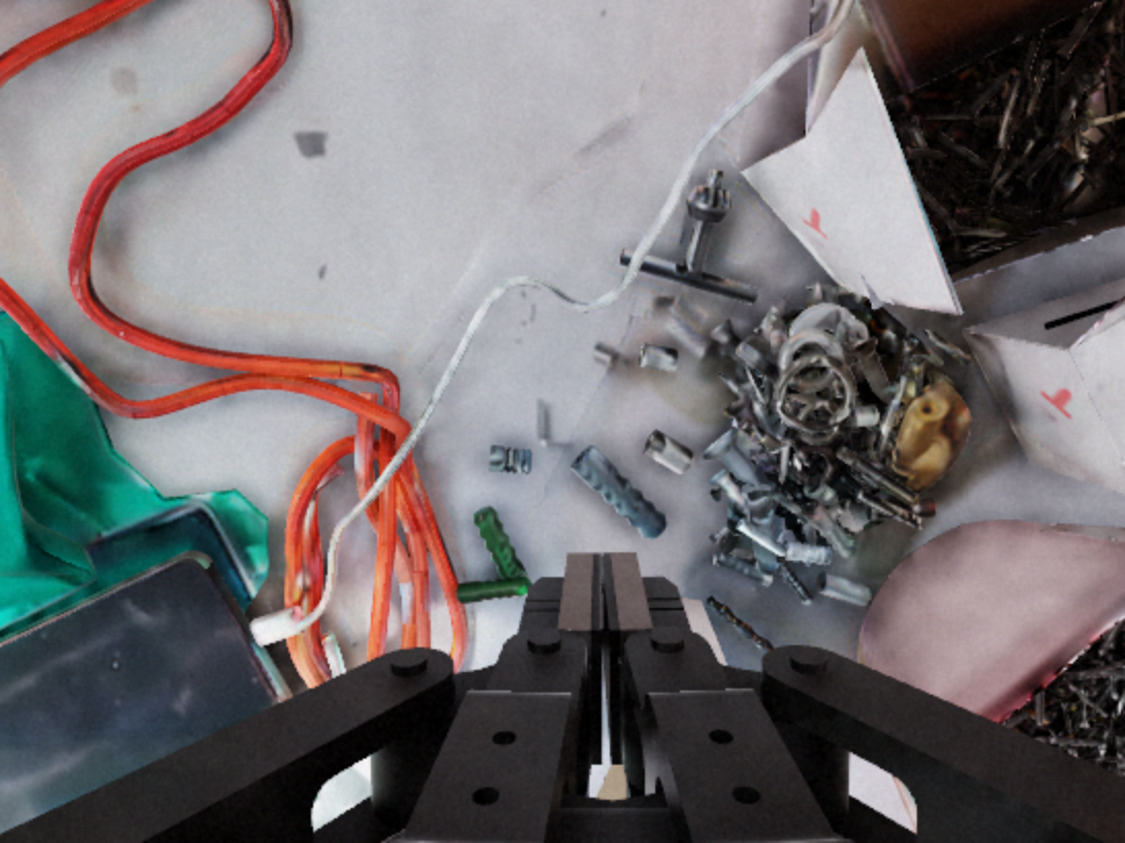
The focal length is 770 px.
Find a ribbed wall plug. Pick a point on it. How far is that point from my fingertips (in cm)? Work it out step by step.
Where the fingertips would meet: pixel (602, 614), depth ≈ 14.7 cm
Ribbed wall plug: pixel (584, 466), depth ≈ 28.2 cm
Ahead = object depth − fingertip depth = 28.2 − 14.7 = 13.5 cm
Right of the fingertips ≈ -0.2 cm
Down from the fingertips ≈ -1.4 cm
Straight-line distance = √(ahead² + right² + down²) = √(13.5² + (-0.2)² + (-1.4)²) = 13.6 cm
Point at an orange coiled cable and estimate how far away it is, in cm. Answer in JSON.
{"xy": [106, 13], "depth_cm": 24.9}
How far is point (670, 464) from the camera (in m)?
0.286
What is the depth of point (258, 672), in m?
0.287
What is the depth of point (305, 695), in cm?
9.7
